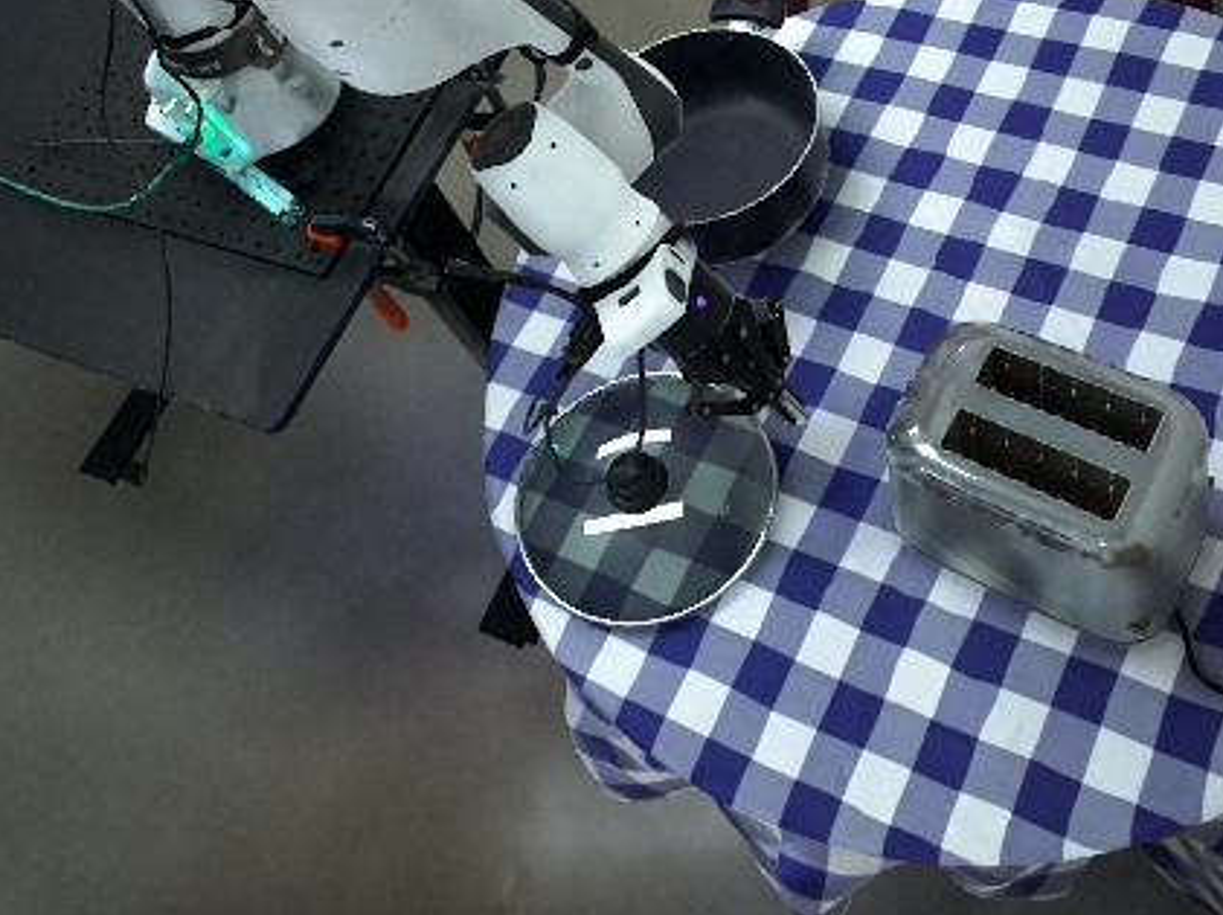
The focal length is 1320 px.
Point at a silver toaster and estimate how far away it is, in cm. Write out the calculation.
Position in the image: (1000, 451)
Opposite edges: (895, 406), (1202, 546)
Size in pixels = √((1202 - 895)² + (546 - 406)²) = 337 px
True size ≈ 25.8 cm
Depth = focal length · true size / size in pixels = 1320 · 25.8 / 337 = 101.1 cm
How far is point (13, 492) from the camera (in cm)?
234.5
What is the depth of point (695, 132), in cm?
142.5
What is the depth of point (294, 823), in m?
1.900
